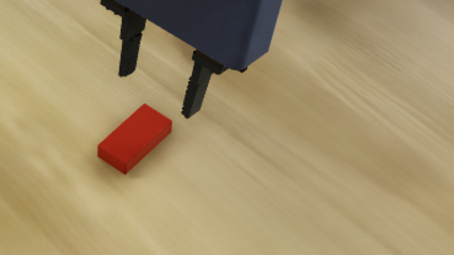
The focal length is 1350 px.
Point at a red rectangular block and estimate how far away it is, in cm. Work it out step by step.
Location: (128, 145)
Opposite edges: (107, 163), (161, 113)
Apparent size = sqrt((161 - 107)^2 + (163 - 113)^2) = 74 px
True size: about 6.3 cm
Depth = focal length * true size / apparent size = 1350 * 6.3 / 74 = 114.9 cm
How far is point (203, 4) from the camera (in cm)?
96.3
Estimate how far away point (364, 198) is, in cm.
105.9
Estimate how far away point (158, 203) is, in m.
1.06
